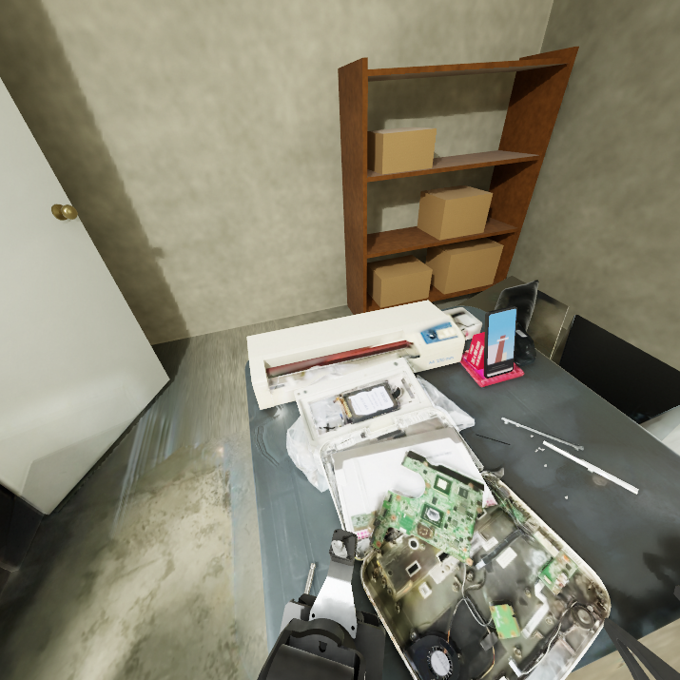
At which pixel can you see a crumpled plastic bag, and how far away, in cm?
(300, 436), 57.1 cm

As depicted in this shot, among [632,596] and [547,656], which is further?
[632,596]

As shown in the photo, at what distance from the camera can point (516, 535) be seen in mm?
458

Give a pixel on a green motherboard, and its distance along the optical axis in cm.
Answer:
(462, 501), 47.5 cm

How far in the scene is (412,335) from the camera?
74.4 centimetres

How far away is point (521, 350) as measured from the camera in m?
0.78

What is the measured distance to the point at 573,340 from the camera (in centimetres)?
92.6

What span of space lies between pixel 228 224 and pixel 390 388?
1691mm

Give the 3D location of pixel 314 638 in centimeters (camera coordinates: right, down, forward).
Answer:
(-2.2, 25.3, 24.6)

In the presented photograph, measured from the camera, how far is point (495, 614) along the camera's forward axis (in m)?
0.38

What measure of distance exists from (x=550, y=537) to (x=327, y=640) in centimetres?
38.5

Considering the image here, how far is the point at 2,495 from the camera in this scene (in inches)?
42.30

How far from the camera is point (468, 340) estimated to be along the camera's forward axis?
33.80 inches

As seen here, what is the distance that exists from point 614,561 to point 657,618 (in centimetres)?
6.3

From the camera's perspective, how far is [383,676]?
0.35 m

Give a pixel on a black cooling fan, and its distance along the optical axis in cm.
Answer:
(426, 651), 35.5 cm

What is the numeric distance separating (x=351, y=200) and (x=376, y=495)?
1.75 meters

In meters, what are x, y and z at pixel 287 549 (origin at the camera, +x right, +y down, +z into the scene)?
(-0.083, 0.330, 0.461)

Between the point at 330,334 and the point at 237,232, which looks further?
the point at 237,232

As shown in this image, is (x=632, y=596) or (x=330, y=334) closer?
(x=632, y=596)
